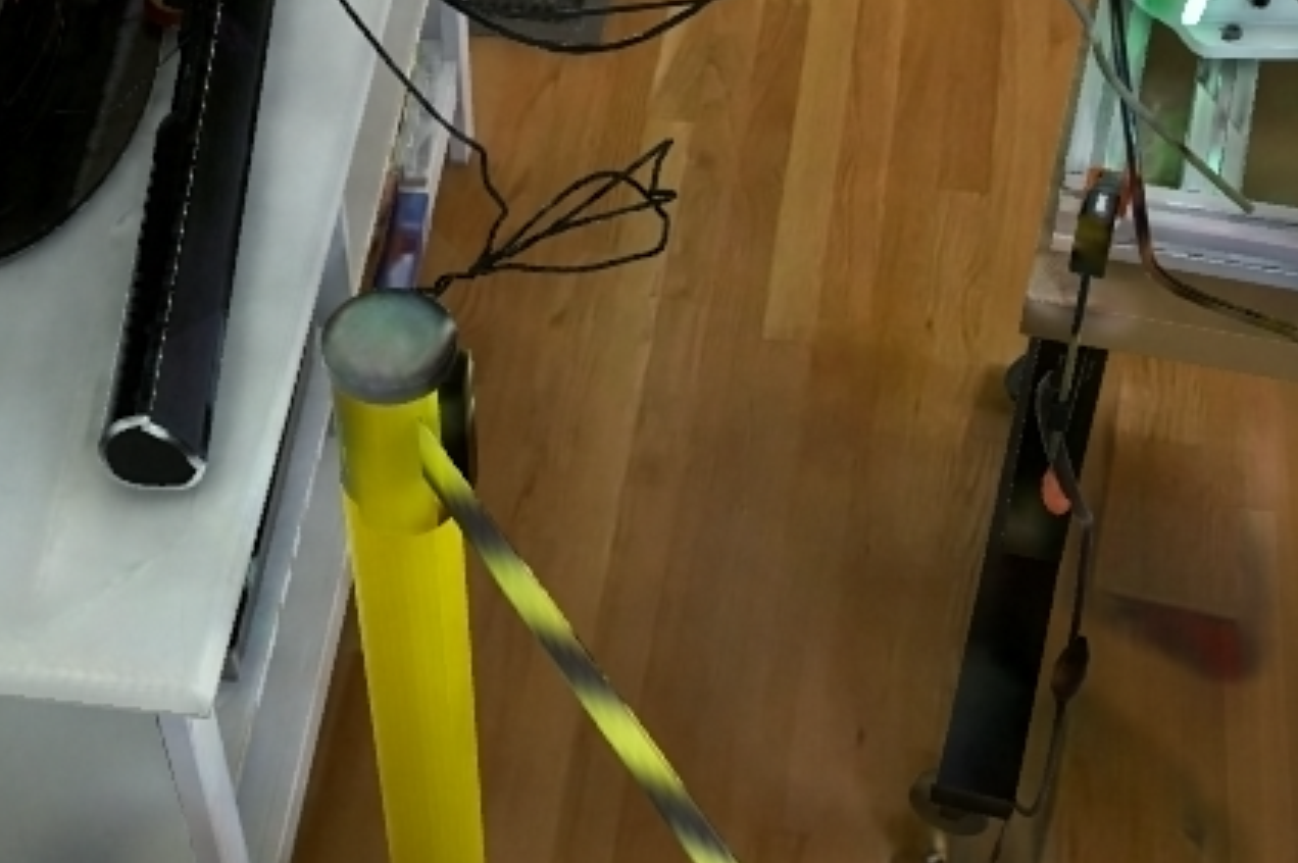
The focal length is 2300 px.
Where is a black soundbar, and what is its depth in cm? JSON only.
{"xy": [169, 270], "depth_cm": 162.9}
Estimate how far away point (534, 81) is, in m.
2.785
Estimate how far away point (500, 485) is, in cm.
238.9
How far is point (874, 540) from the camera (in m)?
2.314
